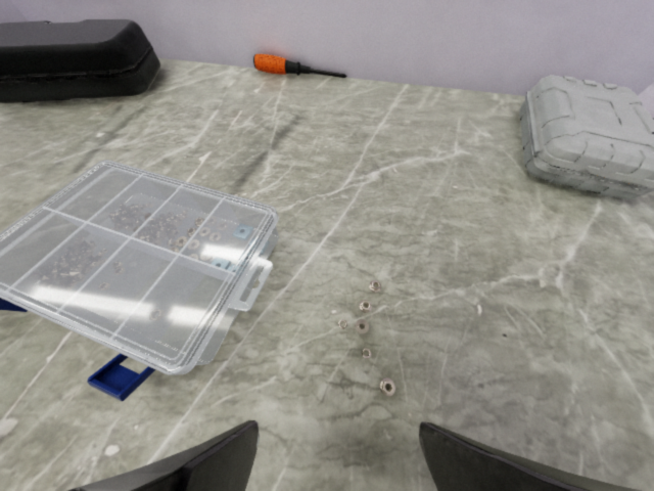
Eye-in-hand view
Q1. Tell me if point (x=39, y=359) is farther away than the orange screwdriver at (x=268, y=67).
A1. Nope.

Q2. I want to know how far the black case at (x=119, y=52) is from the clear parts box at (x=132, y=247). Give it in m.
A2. 0.379

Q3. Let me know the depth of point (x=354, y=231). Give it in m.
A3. 0.222

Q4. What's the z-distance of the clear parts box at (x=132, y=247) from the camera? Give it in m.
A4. 0.160

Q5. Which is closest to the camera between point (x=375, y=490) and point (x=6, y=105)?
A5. point (x=375, y=490)

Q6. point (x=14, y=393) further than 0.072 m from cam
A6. Yep.

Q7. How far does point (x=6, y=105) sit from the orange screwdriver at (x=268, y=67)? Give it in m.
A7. 0.443

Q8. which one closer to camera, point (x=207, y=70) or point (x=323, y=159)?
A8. point (x=323, y=159)

